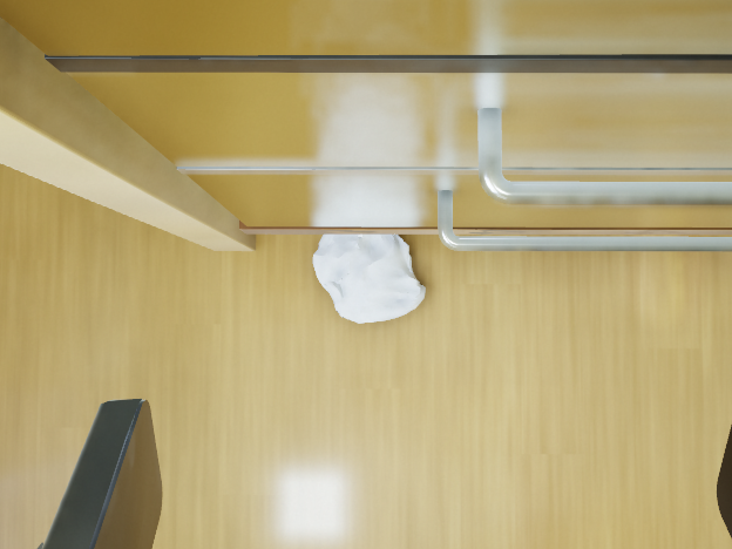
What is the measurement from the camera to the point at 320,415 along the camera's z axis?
95.8cm

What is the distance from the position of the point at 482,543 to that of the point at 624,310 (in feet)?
0.949

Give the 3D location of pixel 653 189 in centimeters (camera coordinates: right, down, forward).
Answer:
(11.9, -3.5, 37.2)

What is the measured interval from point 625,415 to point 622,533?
12.3cm

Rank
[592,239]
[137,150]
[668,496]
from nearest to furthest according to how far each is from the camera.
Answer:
[137,150]
[592,239]
[668,496]

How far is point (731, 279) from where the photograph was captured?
965 mm

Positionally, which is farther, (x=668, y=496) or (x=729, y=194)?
(x=668, y=496)

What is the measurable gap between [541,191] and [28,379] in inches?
29.30

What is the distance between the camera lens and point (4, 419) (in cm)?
95.8

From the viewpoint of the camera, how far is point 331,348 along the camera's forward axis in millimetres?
962

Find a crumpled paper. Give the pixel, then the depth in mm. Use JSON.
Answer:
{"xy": [391, 291], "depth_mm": 928}

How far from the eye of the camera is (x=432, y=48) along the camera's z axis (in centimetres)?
29.5

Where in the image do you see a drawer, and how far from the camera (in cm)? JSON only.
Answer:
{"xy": [244, 120], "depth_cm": 39.8}

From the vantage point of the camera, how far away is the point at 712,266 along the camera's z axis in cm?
96.6

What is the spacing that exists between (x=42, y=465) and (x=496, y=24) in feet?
2.724

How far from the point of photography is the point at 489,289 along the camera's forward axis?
966mm

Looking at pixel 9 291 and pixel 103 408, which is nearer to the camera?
pixel 103 408

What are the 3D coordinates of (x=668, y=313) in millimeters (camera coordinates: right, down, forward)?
(323, 42, 963)

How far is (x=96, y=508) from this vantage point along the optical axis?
11.2cm
